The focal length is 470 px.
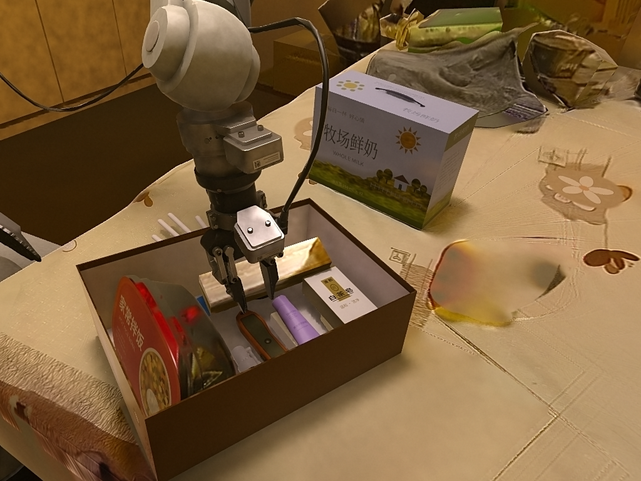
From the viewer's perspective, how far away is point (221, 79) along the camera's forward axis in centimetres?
41.2

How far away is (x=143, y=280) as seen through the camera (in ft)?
1.915

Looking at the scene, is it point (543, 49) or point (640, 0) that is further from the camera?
point (640, 0)

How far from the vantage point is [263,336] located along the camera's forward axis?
636 millimetres

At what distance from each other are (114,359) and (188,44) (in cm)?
33.6

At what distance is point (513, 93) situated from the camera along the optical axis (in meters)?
1.400

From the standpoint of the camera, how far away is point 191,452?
492mm

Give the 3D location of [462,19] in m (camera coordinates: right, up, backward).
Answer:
(0.439, 0.680, -1.464)

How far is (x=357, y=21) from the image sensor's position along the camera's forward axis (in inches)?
79.19

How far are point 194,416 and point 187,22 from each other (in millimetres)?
361

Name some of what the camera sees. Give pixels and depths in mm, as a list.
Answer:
- purple cream tube (304, 327): 625 mm
- milk carton box (380, 161): 877 mm

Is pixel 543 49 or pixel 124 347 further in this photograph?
pixel 543 49

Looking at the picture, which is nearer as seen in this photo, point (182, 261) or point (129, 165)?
point (182, 261)

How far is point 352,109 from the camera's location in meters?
0.860

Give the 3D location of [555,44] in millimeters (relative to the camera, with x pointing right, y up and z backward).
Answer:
(686, 571, -1385)

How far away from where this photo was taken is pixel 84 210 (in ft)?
5.879

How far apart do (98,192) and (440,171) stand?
1528 millimetres

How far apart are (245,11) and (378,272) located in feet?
1.170
